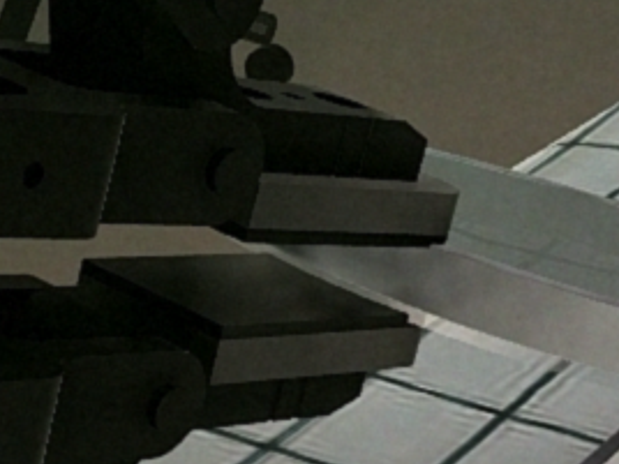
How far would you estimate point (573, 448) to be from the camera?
0.59m

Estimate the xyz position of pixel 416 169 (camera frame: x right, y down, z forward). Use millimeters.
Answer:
(12, -7, 285)

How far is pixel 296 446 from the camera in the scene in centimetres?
58.1

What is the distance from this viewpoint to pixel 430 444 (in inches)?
23.07

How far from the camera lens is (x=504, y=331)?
0.28 m

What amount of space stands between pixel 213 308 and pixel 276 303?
0.034 ft

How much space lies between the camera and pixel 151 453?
10.20 inches

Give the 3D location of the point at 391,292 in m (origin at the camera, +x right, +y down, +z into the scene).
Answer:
(0.009, 0.007, 0.287)

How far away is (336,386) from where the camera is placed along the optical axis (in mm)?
287

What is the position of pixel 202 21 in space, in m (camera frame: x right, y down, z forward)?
(-0.010, -0.020, 0.244)

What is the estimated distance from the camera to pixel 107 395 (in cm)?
25.1

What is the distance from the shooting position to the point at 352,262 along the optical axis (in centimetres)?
29.0

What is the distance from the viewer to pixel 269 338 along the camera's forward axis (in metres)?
0.27
